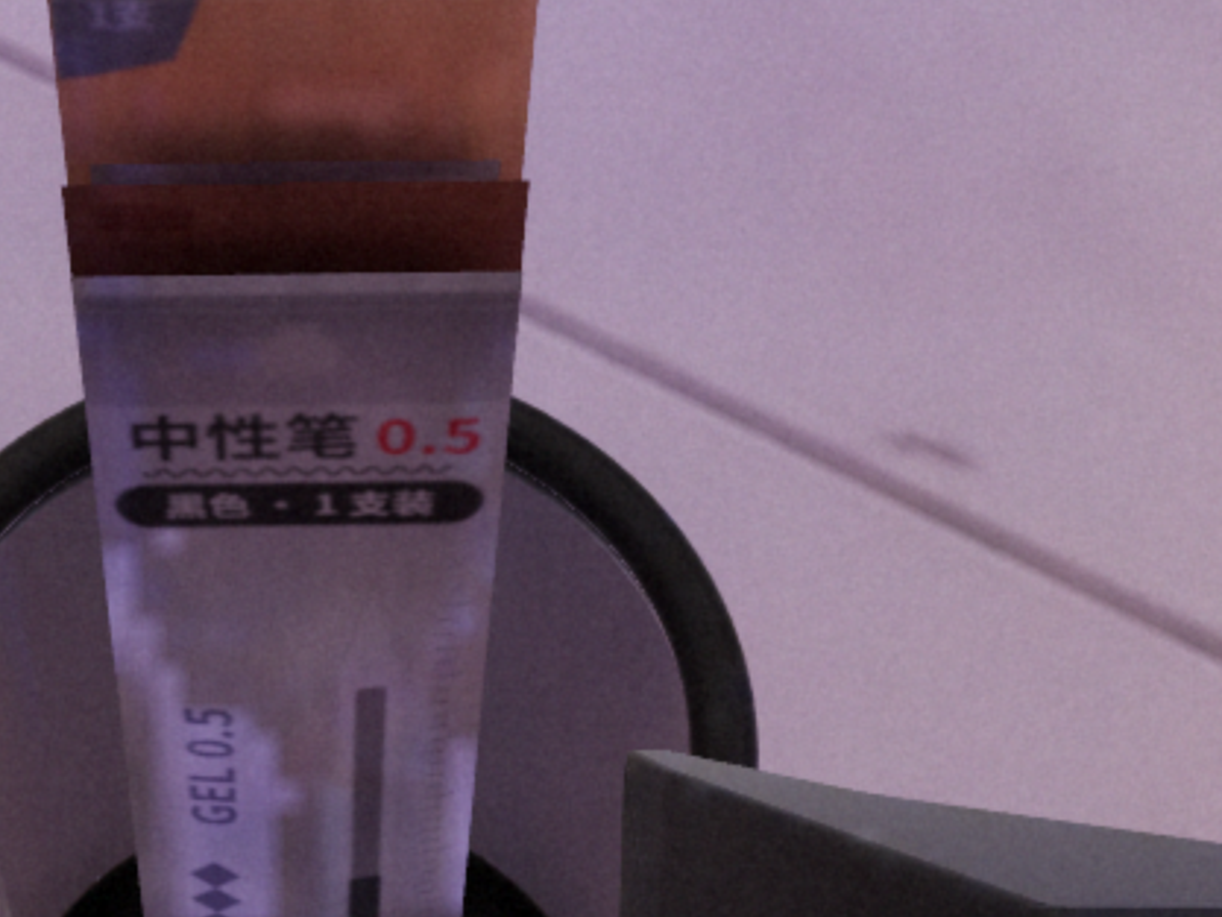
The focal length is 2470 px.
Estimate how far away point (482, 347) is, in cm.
17.7
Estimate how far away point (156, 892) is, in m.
0.238
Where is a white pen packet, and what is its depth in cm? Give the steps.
Pixel: (244, 669)
Endpoints: (111, 634), (489, 634)
Apparent size = 489 - 111 = 378 px
True size: about 3.1 cm
Distance from the camera = focal length * true size / apparent size = 2470 * 3.1 / 378 = 20.3 cm
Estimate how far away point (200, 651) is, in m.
0.205
